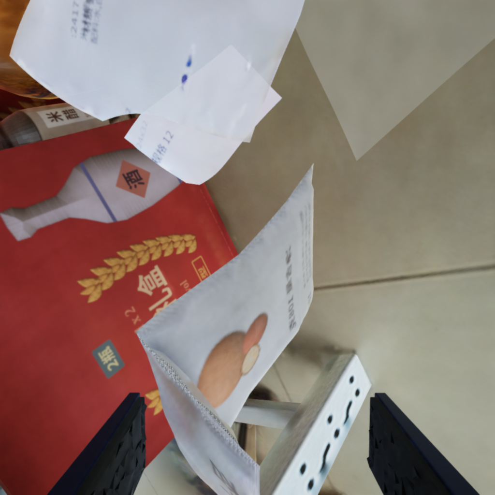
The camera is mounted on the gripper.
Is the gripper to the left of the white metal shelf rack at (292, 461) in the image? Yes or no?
yes
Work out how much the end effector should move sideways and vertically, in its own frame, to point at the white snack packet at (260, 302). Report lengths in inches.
The sideways and vertical offset from the gripper's axis to the white snack packet at (260, 302) is 0.1 inches right and 1.4 inches up.
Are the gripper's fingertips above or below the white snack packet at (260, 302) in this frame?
The gripper's fingertips appear below the white snack packet at (260, 302) in the frame.
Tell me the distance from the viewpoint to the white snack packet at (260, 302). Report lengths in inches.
The camera is 6.9 inches from the white snack packet at (260, 302).
